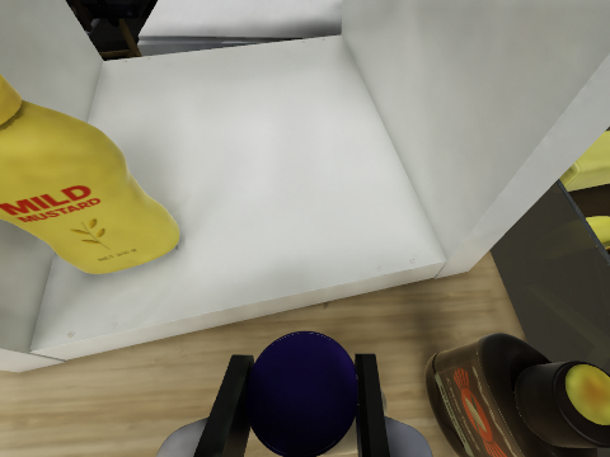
Query: the depth at the spot at column 357, row 187 in centimetres?
Result: Roughly 31 centimetres.
Query: Estimate the distance from the camera to the yellow mustard bottle @ column 1, row 172. I need it in centimetres.
Result: 18 centimetres.
Query: Give me the depth of the spot at column 398, row 135. I need it in centimetres.
Result: Its depth is about 32 centimetres.
Query: Need depth of the spot at column 5, row 399 from the camera. I need it in centimetres.
Result: It's 27 centimetres away.
Query: How far is the spot at column 88, row 264 from me, looking through this camera in centimetres?
Result: Close to 26 centimetres.
